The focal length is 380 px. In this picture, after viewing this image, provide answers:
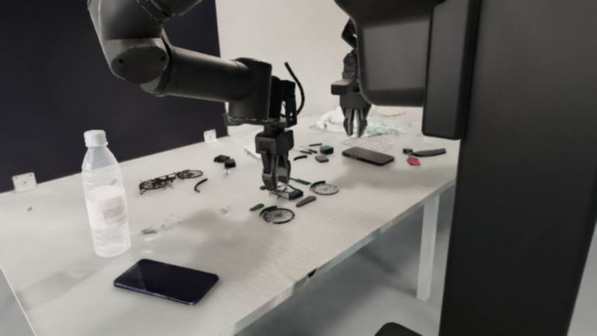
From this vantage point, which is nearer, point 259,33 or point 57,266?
point 57,266

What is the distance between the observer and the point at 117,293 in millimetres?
603

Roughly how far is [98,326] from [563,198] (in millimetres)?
650

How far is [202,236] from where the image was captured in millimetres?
758

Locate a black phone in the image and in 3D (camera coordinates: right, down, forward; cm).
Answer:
(378, 160), at (22.9, -2.1, 110.1)

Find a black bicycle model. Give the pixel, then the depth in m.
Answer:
[156, 183], 0.991 m

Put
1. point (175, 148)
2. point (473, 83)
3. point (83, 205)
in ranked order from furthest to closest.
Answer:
1. point (175, 148)
2. point (83, 205)
3. point (473, 83)

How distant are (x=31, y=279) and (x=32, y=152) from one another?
1.700 ft

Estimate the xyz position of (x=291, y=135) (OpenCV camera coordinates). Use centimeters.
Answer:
(-1.7, -7.3, 86.6)

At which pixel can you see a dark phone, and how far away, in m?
[149, 282], 0.611 m

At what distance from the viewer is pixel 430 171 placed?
104.0 cm

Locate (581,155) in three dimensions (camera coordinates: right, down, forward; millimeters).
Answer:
(345, -15, 466)

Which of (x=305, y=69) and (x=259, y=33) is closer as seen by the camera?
(x=259, y=33)

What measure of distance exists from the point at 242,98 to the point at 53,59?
25.55 inches

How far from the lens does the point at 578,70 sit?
0.445m

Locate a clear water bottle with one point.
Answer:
[109, 187]

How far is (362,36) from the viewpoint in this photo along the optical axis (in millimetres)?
602

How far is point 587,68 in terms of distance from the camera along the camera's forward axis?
43.9 centimetres

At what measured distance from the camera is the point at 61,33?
1.013 meters

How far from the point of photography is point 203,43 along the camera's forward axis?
131.3 centimetres

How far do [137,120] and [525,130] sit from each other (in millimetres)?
1080
